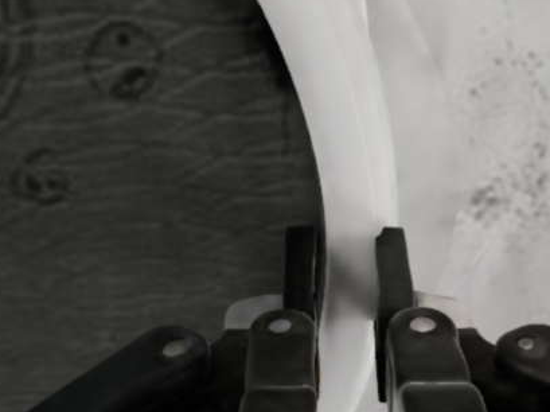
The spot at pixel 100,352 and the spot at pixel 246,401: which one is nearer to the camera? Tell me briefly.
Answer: That would be the spot at pixel 246,401.
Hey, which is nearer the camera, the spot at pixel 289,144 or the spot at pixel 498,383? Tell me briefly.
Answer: The spot at pixel 498,383 is in front.
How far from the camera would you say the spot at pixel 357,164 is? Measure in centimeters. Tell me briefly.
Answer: Somewhere near 17.0 cm.
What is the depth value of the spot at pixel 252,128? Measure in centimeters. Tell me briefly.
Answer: Roughly 18.1 cm.
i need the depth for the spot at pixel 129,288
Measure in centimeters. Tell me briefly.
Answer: Maybe 20.3 cm.
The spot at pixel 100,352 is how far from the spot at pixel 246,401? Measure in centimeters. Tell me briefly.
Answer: 10.0 cm
